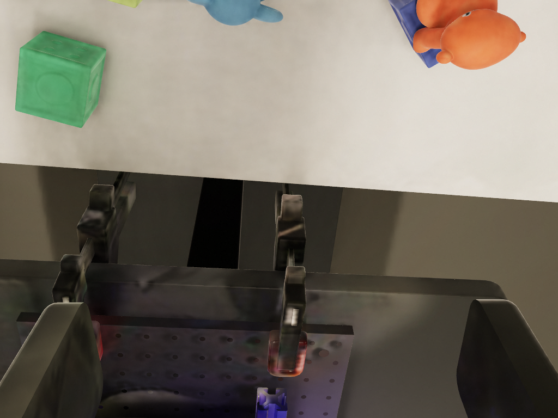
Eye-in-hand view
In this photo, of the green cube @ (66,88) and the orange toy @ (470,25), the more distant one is the green cube.
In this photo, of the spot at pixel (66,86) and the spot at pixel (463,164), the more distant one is the spot at pixel (463,164).
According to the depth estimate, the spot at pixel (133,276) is 19 inches from the camera.
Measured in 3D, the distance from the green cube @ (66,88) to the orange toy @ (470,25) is 12 inches.
